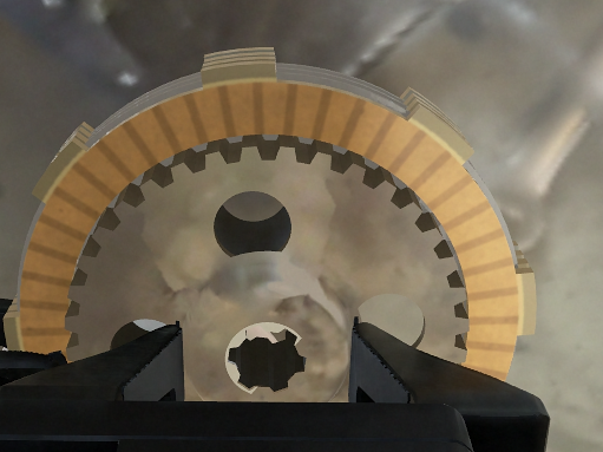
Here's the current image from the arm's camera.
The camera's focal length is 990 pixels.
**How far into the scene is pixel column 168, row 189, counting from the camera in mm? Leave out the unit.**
206

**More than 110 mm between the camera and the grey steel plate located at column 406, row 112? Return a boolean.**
True

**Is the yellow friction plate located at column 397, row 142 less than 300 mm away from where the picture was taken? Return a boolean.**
True

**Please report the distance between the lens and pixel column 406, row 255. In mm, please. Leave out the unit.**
214

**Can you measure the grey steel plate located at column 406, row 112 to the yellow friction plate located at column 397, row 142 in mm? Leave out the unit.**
7

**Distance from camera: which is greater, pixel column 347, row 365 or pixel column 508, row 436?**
pixel column 347, row 365

